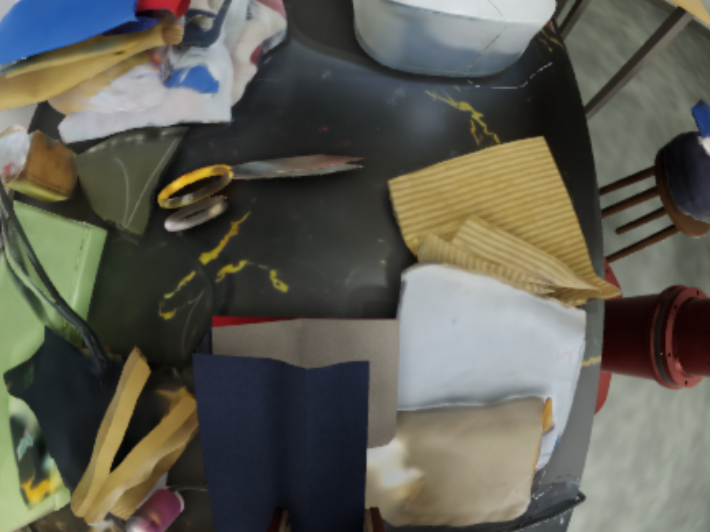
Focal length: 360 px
Input: What is the depth value of the small pink cylinder at x=160, y=518 (millimeters)?
Output: 202
Input: At what distance from the camera does the spot at pixel x=479, y=160 appear (millimeters)?
Output: 282
Input: Need to know the nearer one: the spot at pixel x=262, y=347 or the spot at pixel x=636, y=232.
Output: spot at pixel x=262, y=347
Input: what depth is the spot at pixel x=595, y=119 at
Give it in millimeters.
Output: 1157
